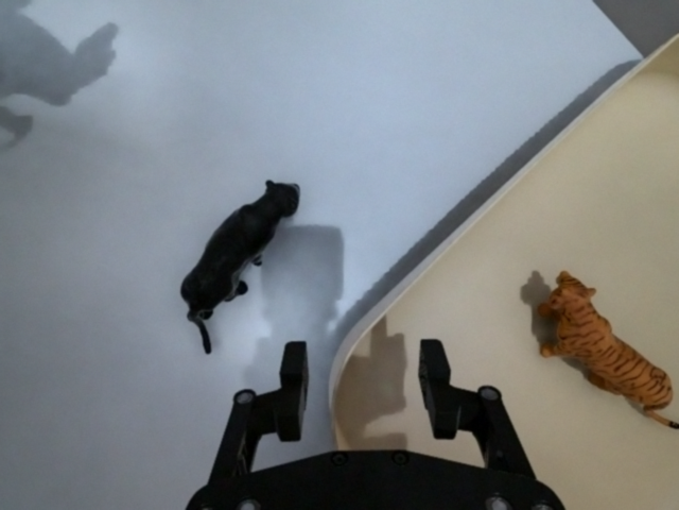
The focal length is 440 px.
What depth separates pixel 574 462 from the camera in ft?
0.920

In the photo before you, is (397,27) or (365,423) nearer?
(365,423)

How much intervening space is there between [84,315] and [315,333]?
0.450 feet

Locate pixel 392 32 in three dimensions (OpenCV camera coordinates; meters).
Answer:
(0.036, -0.154, 0.306)

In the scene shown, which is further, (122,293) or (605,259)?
(605,259)

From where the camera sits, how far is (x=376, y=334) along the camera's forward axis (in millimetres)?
273

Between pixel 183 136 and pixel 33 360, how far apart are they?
0.158 meters

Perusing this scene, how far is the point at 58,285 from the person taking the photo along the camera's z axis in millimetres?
260

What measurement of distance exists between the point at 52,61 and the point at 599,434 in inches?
16.57

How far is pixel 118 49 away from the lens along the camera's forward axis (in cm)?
28.2

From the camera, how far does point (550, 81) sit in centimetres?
31.6

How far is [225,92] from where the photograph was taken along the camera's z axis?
28.6 cm

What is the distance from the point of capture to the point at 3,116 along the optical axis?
0.268 meters

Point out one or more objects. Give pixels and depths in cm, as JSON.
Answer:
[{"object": "orange tiger toy", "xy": [590, 335], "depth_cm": 23.8}, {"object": "black panther toy", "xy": [225, 255], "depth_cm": 22.0}]

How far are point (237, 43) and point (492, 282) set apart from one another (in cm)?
23.1

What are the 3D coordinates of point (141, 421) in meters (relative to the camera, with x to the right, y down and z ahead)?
(-0.115, 0.097, 0.257)

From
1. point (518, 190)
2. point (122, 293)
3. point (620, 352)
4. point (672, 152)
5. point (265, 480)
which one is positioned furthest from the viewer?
point (672, 152)

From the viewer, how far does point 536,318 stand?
0.289 metres
